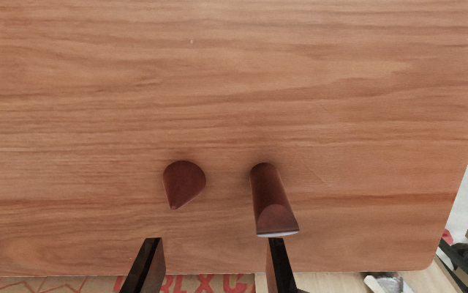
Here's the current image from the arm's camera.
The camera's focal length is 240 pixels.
**Question:** How far forward of the tool tip is the tall brown cylinder, along the tool axis? (Unit: centimetres)
**Answer:** Roughly 5.3 cm

**Question:** How far forward of the tool tip is the short wide brown cone, along the tool axis? (Unit: centimetres)
**Answer:** Roughly 7.9 cm

**Question:** How far forward of the tool tip is the spot at pixel [401, 151], along the tool axis? (Unit: centimetres)
**Answer:** Roughly 10.6 cm

**Question:** How far forward of the tool tip is the spot at pixel [160, 74], along the tool axis? (Unit: centimetres)
**Answer:** Roughly 10.6 cm

**Question:** How far forward of the tool tip is the spot at pixel [284, 70], along the tool axis? (Unit: centimetres)
**Answer:** Roughly 10.6 cm

**Question:** on the wrist cam picture how far up or down is the spot at pixel [284, 70] from where the fingers aim
(Unit: centimetres)
**Answer:** Up by 7.5 cm

**Question:** Looking at the gripper, is the tall brown cylinder off to its left or its right?
**Answer:** Right

